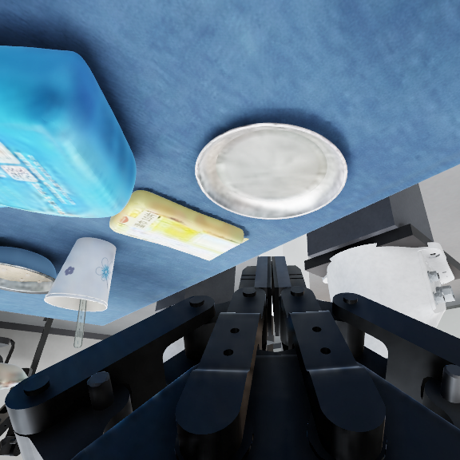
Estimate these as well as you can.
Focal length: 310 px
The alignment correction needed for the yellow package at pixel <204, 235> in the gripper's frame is 0.075 meters to the left and 0.044 meters down.
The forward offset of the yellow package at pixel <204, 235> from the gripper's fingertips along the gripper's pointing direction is 0.216 meters.
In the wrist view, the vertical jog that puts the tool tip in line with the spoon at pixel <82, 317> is 0.169 meters down.
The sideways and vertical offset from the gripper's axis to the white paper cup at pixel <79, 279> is 0.238 meters to the left and 0.103 meters down.
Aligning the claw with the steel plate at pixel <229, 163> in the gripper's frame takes 0.036 meters to the left and 0.045 meters up.
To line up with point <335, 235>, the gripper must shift right.
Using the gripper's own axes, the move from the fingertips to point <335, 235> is 0.099 meters to the right, 0.069 meters down and 0.292 meters forward.
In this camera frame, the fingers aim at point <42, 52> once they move up.
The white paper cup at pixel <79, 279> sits 0.342 meters from the gripper's fingertips.
